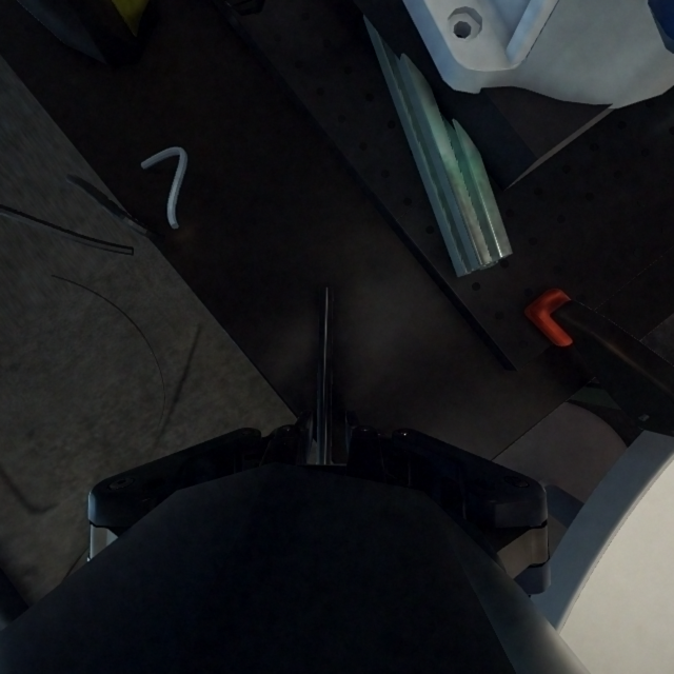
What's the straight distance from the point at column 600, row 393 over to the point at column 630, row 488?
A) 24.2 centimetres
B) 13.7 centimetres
B

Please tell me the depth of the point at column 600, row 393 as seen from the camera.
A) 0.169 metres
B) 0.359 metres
A

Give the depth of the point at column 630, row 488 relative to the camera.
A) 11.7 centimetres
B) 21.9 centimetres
B

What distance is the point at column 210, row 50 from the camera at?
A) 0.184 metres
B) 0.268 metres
A

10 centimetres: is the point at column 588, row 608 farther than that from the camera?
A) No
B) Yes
B

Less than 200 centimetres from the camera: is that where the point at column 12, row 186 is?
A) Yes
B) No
A

